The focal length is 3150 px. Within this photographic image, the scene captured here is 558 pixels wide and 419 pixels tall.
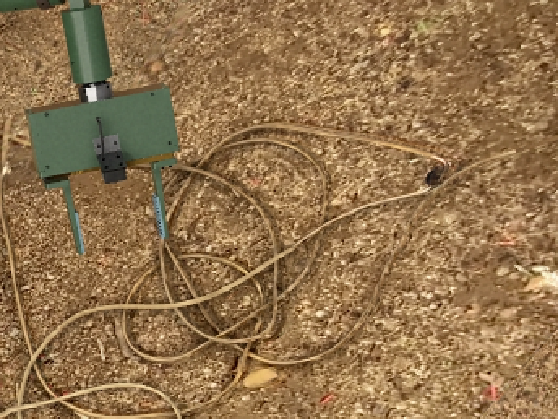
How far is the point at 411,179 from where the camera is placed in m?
3.812

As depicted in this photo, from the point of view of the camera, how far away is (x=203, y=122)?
151.61 inches

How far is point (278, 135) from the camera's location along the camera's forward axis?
3842mm

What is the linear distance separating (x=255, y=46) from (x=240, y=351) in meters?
0.438

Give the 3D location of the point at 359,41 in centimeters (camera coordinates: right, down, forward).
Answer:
(10.0, -20.9, 392.5)

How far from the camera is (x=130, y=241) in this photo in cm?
375.8

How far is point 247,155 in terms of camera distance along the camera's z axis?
3.828 m

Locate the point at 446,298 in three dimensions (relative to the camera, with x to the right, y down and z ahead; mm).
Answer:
(198, 104, 3729)

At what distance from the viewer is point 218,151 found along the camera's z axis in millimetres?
3826

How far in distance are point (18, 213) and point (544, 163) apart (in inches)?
25.18

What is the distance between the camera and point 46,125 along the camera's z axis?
11.048 feet

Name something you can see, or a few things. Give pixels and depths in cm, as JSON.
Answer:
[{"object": "brown cable", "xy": [440, 172], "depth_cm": 380.8}]

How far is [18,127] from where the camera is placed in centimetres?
383.7

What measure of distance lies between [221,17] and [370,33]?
0.615ft

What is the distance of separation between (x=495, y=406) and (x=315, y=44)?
1.792 ft
